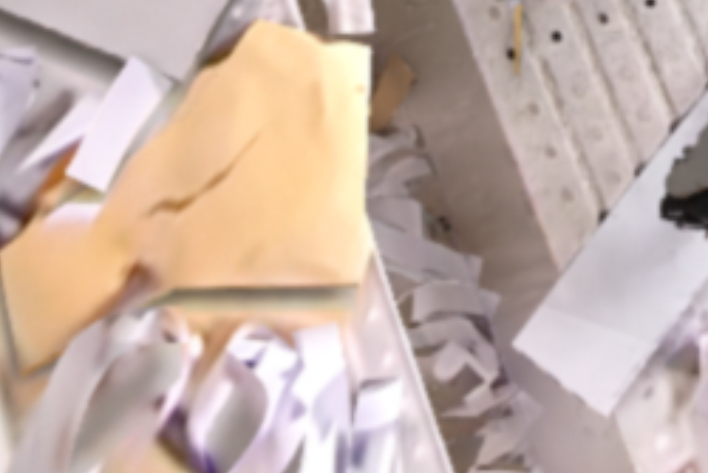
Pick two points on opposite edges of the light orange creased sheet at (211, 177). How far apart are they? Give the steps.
True size ~ 36.1 cm
Endpoints: (34, 224), (367, 136)
Apparent size = sqrt((367 - 34)**2 + (224 - 136)**2) = 344 px
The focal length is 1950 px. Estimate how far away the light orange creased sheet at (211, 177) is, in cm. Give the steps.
Distance = focal length * true size / apparent size = 1950 * 36.1 / 344 = 204.6 cm
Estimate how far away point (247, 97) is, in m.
2.021
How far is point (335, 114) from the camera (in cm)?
199.8
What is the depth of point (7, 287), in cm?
201.1
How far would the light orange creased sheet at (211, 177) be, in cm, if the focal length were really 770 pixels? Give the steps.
Distance = focal length * true size / apparent size = 770 * 36.1 / 344 = 80.8 cm
